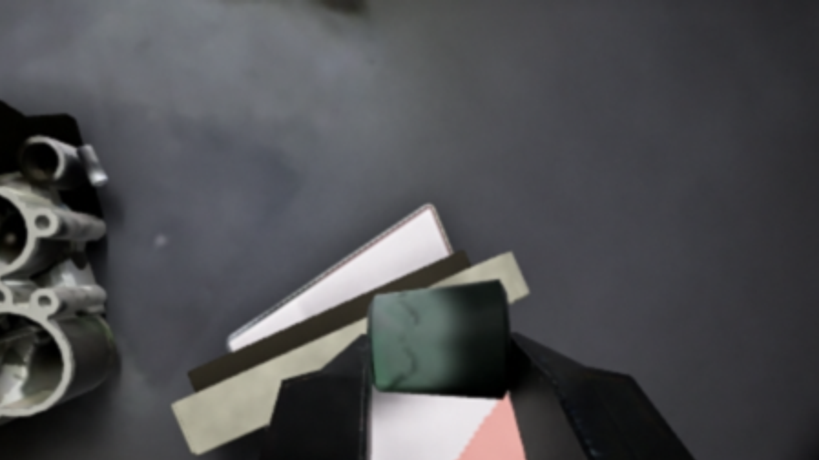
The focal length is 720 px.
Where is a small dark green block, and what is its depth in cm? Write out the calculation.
Pixel: (409, 345)
Edges: (438, 287), (438, 396)
Span in pixels = 396 - 287 = 109 px
Physical span ≈ 2.0 cm
Depth = focal length * physical span / span in pixels = 720 * 2.0 / 109 = 13.2 cm
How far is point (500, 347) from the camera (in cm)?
12.4
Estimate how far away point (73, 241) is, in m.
0.239
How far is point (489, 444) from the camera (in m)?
0.239
